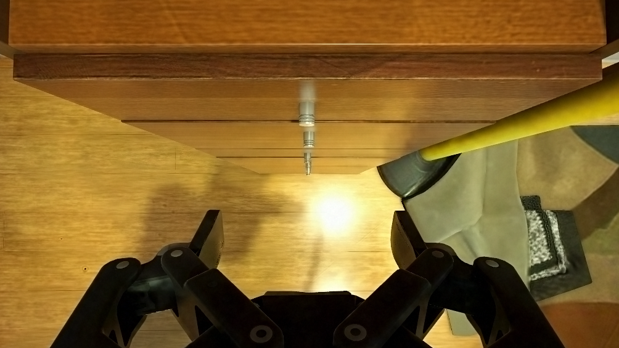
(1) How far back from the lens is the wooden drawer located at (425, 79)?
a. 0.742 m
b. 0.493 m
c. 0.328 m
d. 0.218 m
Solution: d.
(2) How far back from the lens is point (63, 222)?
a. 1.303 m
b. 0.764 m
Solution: a.
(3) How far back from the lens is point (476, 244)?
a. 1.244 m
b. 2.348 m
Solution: a.
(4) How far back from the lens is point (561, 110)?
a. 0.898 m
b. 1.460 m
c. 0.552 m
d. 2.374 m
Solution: c.
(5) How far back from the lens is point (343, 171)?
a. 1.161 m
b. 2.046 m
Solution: a.
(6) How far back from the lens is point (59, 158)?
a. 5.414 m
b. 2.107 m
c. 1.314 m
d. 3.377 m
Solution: c.
